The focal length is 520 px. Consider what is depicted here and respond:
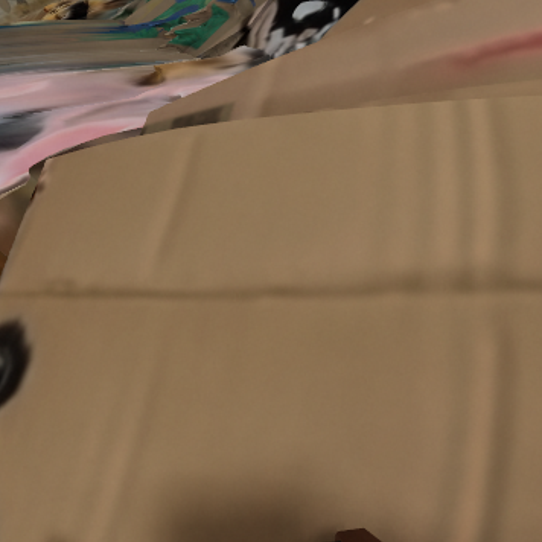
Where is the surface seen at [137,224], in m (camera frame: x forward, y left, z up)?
(0.127, 0.033, 0.012)

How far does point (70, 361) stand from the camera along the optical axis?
4.52 inches

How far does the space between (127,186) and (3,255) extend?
0.07 metres

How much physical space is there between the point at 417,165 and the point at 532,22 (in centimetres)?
6.3

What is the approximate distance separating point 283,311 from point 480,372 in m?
0.04

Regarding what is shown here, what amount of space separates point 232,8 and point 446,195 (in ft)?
1.09

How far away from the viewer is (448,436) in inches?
3.04

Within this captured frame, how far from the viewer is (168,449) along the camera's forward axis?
9.5 cm

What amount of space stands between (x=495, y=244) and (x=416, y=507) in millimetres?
46

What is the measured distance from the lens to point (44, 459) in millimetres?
104

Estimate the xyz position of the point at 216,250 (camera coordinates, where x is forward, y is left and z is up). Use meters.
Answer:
(0.113, 0.012, 0.004)

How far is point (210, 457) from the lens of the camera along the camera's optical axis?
0.09 meters

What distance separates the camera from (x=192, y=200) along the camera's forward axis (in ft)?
0.40

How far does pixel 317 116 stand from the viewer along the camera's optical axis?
0.392ft

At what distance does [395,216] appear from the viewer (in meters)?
0.10

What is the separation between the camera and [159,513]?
0.09 metres

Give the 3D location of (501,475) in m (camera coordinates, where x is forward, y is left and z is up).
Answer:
(0.071, -0.037, -0.030)
